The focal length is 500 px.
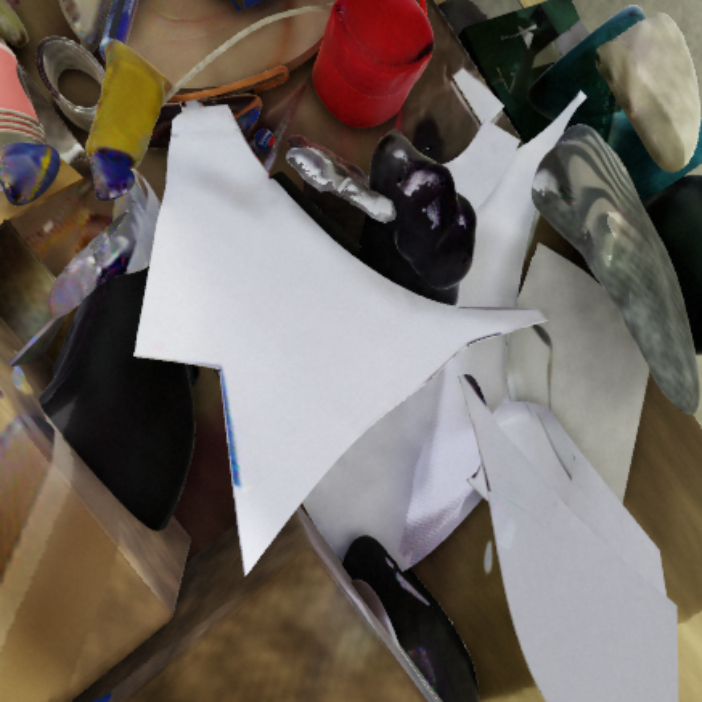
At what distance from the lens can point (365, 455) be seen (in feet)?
1.428

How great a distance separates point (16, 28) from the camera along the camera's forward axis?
1.209 feet

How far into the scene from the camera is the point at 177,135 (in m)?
0.351

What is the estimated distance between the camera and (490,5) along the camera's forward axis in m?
1.038

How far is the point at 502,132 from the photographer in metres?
0.474

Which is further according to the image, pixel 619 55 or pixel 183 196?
pixel 619 55

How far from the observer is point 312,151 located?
35.0cm

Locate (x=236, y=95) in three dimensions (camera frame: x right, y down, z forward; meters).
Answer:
(-0.094, -0.212, 0.407)

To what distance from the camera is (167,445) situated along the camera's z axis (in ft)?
1.160

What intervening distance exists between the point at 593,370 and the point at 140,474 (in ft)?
1.334

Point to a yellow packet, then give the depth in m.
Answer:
(142, 82), 0.310 m

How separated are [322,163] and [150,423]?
0.218 metres

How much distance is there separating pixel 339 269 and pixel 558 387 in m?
0.250

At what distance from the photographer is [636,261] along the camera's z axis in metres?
0.413

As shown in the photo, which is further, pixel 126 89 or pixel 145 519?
pixel 145 519

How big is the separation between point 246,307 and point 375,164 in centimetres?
16.6

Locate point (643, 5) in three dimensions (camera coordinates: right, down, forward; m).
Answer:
(0.698, -0.825, 1.134)

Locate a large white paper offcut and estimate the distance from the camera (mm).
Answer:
(296, 407), 243 mm

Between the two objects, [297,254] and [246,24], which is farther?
[246,24]
